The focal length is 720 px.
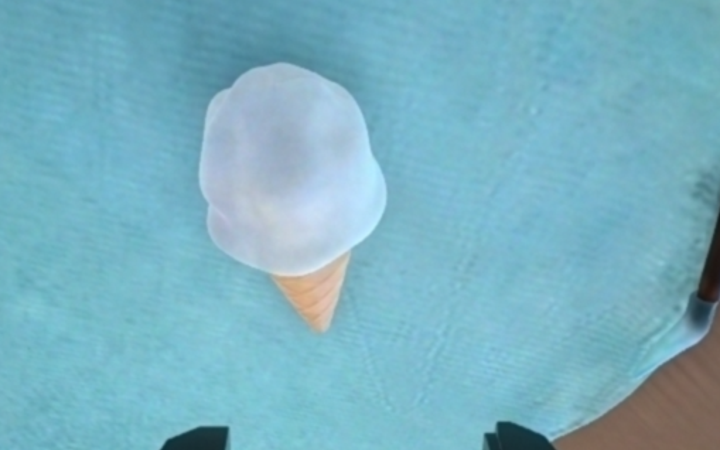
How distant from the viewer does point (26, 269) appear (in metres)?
0.209

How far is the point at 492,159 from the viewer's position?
18.8 centimetres

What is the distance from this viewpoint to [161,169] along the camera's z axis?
0.622 ft

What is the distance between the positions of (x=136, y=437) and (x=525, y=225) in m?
0.153

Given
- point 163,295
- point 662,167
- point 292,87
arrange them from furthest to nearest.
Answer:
point 163,295 → point 662,167 → point 292,87

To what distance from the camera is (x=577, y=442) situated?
252 mm

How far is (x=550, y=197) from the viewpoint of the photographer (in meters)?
0.194

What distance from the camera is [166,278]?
0.689ft

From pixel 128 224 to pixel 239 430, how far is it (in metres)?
0.089

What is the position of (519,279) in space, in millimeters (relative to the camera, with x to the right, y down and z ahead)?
(46, 16, 209)

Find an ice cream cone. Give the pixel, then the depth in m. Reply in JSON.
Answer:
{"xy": [296, 132], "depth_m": 0.140}

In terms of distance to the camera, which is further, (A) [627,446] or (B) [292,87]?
(A) [627,446]

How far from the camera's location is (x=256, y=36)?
170mm

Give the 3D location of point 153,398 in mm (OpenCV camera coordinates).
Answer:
(-69, 58, 238)

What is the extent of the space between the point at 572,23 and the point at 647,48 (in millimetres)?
19

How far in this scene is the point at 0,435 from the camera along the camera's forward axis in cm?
24.9

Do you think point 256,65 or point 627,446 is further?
point 627,446

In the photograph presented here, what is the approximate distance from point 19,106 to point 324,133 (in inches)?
3.48
